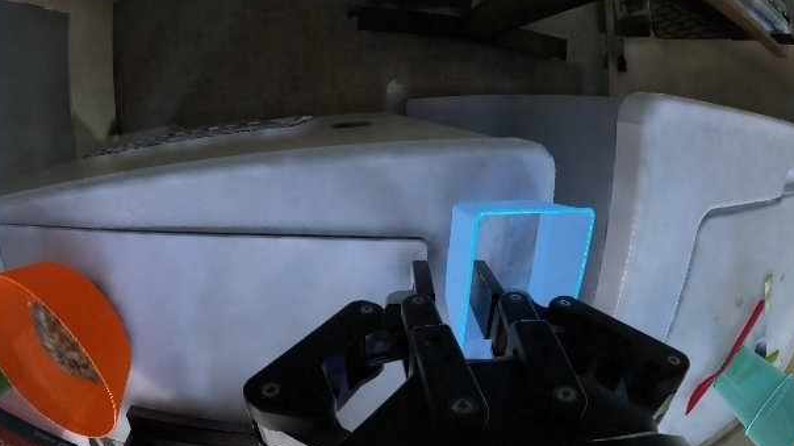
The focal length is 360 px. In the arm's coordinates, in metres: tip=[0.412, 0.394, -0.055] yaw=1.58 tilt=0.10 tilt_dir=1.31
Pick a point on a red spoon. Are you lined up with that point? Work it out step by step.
Red spoon: at (743, 336)
Spot straight below the gripper: (439, 265)
Offset right in the image ~ 0.369 m
Offset up in the image ~ -0.112 m
Image right, in the arm's axes = (cos(yaw), sin(yaw)) = (cos(1.58), sin(1.58)) = (-0.009, 1.000)
Image up, in the arm's axes = (-sin(yaw), cos(yaw)) = (-1.000, -0.009)
Move = offset right * image right + offset up * image up = 0.369 * (-0.009, 1.000) + (-0.112) * (-1.000, -0.009) = (0.109, 0.370) m
Goal = tip + move = (0.412, 0.394) + (0.109, 0.370) = (0.521, 0.764) m
Length of the move = sqrt(0.109**2 + 0.370**2) = 0.386 m
Lined up (within 0.02 m)? 0.386 >= 0.02, so no
